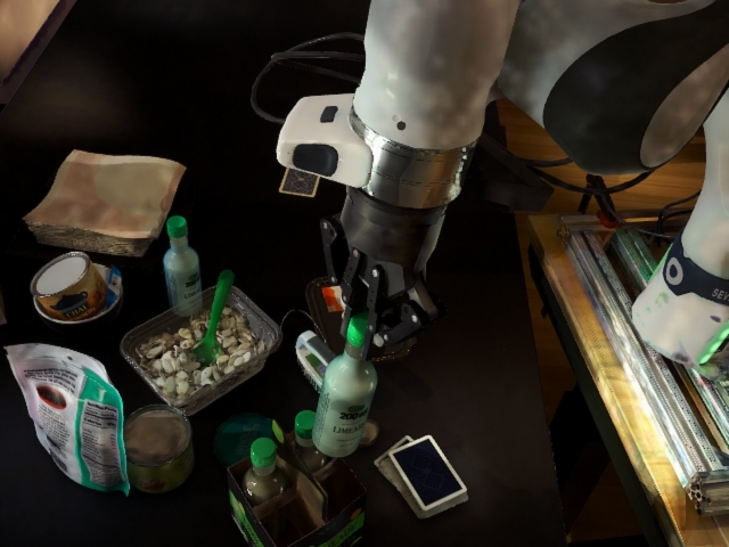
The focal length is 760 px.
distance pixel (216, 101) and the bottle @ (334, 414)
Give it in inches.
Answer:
38.8
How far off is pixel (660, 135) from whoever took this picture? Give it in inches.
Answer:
17.0
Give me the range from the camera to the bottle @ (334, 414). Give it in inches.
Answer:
27.0
